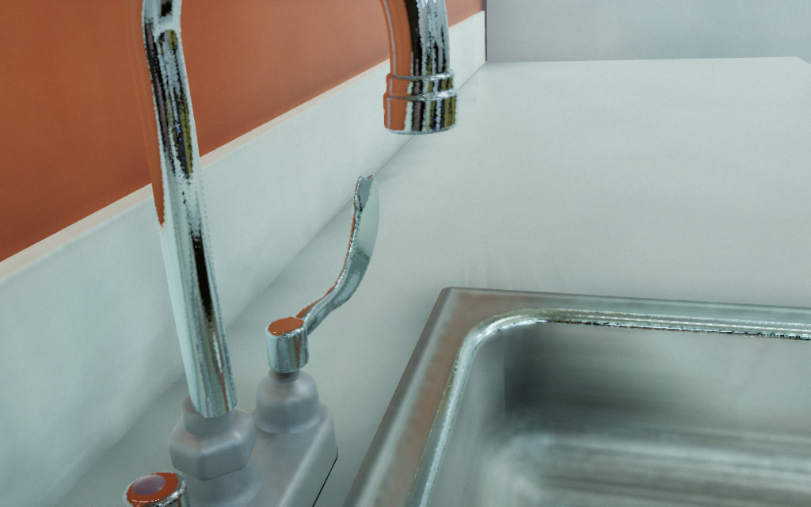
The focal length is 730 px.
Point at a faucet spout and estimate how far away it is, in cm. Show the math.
Location: (198, 302)
Endpoints: (156, 210), (205, 203)
Apparent size = sqrt((205 - 156)^2 + (210 - 203)^2) = 49 px
Actual size ≈ 1.6 cm
Depth = focal length * actual size / apparent size = 730 * 1.6 / 49 = 23.8 cm
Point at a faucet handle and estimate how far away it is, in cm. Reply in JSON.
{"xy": [290, 354], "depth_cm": 30.6}
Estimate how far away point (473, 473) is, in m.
0.426
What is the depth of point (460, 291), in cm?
48.9
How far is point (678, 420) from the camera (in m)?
0.459
